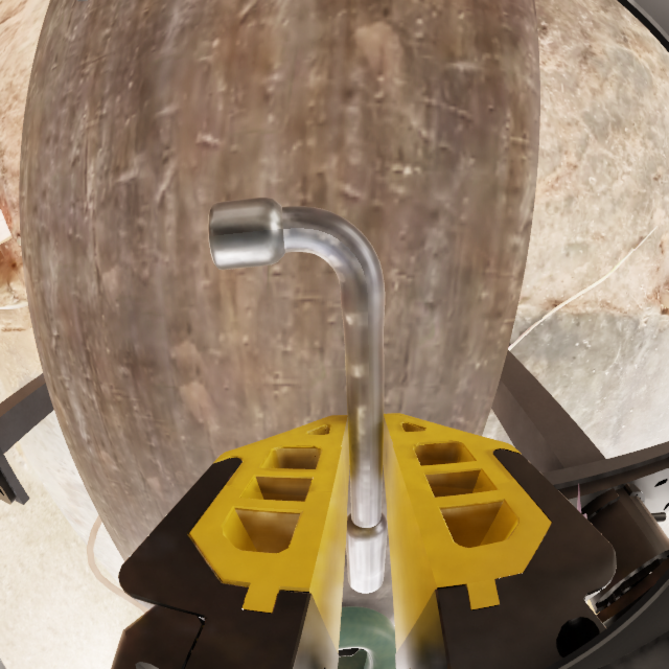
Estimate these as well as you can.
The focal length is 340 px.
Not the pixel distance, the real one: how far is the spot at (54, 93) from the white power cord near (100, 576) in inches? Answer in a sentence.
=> They're about 14.2 inches apart.
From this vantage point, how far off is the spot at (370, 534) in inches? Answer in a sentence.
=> I'd say 3.7 inches.
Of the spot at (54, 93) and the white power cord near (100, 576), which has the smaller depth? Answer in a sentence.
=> The spot at (54, 93) is in front.
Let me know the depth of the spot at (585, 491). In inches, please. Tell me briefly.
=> Looks like 6.1 inches.
